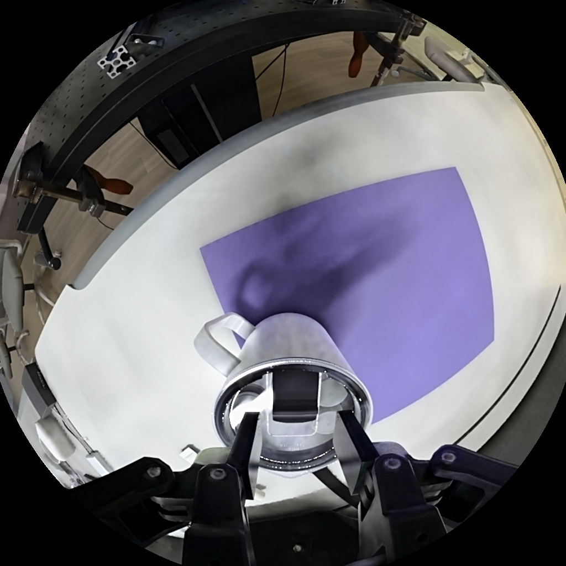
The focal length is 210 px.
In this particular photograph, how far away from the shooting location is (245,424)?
69 millimetres

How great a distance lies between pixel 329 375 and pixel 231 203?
0.548ft

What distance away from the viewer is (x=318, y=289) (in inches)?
7.23

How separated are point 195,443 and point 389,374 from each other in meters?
0.262

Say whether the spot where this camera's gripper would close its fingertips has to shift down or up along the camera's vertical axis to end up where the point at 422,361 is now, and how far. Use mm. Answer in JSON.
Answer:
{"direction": "down", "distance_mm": 22}

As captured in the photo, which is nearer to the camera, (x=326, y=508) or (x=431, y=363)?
(x=431, y=363)

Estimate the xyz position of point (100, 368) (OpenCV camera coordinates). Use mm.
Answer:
(-262, 123, 195)

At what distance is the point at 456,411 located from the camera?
200 mm

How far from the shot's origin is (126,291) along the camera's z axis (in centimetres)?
18.7

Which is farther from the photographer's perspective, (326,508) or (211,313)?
(326,508)

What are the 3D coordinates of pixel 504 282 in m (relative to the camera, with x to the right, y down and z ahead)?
(0.341, -0.001, 0.186)

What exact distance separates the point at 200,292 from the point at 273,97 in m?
1.247

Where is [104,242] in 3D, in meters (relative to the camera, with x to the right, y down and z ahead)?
(-0.232, -0.053, 0.193)

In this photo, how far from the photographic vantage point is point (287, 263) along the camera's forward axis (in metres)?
0.182

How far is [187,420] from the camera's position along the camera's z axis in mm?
198

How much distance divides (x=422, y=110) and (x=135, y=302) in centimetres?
44.7

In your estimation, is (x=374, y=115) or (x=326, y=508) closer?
(x=374, y=115)

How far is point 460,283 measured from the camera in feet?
0.601

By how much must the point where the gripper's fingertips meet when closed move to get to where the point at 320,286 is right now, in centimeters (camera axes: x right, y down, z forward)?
(2.7, -6.6, 10.2)

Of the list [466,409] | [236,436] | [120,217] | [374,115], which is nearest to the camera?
[236,436]

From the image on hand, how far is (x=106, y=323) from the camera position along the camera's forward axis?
0.190m

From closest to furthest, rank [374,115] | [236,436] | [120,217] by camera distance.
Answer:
[236,436]
[374,115]
[120,217]

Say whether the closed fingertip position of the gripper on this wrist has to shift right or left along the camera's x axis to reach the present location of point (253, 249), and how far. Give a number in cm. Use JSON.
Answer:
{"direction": "left", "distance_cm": 3.3}

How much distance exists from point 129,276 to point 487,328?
47.2 cm

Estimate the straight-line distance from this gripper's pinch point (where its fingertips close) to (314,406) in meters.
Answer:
0.014

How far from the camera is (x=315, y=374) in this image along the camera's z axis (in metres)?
0.095

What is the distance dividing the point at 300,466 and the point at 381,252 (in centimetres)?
18.7
